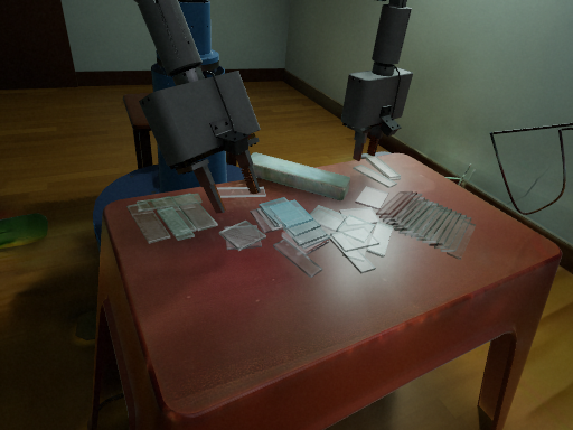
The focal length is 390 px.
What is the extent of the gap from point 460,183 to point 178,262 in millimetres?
1618

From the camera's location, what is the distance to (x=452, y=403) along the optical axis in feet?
3.12

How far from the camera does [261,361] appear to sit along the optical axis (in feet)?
1.31

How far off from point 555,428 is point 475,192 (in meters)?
1.04

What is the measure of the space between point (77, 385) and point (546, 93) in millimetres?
1736

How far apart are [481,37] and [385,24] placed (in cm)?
125.0

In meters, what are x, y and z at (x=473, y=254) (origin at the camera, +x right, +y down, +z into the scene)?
(0.282, 0.060, 0.586)

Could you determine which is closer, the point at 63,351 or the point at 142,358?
the point at 142,358

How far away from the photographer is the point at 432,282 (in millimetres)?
525

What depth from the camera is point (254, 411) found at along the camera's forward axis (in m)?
0.38

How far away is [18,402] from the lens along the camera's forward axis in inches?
33.83

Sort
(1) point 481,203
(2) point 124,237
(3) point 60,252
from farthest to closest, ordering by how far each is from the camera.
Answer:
1. (3) point 60,252
2. (1) point 481,203
3. (2) point 124,237

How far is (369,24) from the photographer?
2.19 meters

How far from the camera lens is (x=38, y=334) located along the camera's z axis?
1008 millimetres

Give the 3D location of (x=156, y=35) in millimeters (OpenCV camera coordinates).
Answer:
(-154, -213, 462)

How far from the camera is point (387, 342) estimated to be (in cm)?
45.4

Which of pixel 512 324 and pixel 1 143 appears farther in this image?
pixel 1 143
